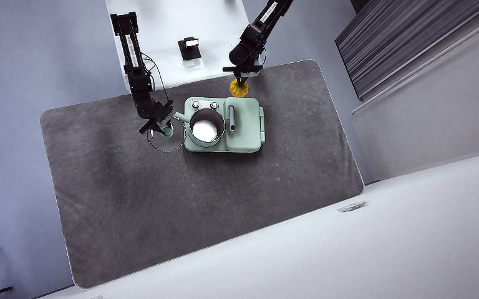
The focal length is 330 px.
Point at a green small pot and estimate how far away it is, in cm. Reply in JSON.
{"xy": [203, 131], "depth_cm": 154.1}
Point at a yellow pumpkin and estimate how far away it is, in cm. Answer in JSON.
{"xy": [235, 88], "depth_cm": 144.5}
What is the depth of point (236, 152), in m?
1.569
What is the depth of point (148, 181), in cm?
148.2
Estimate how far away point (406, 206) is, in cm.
78.2
